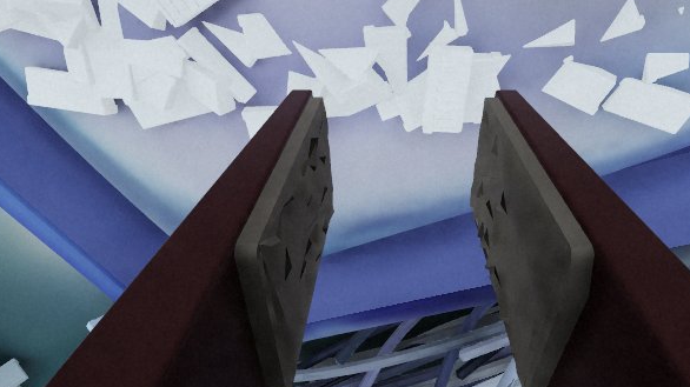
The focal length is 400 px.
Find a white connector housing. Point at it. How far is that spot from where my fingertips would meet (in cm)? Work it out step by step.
Where the fingertips would meet: at (402, 153), depth: about 7.2 cm
White connector housing: at (451, 68), depth: about 8.8 cm
Ahead = object depth - fingertip depth = 8.8 - 7.2 = 1.6 cm
Right of the fingertips: about 1.1 cm
Down from the fingertips: about -2.0 cm
Total distance = sqrt(ahead^2 + right^2 + down^2) = sqrt(1.6^2 + 1.1^2 + (-2.0)^2) = 2.8 cm
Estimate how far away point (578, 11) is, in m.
0.083
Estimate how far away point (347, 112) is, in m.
0.104
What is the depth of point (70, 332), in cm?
21.6
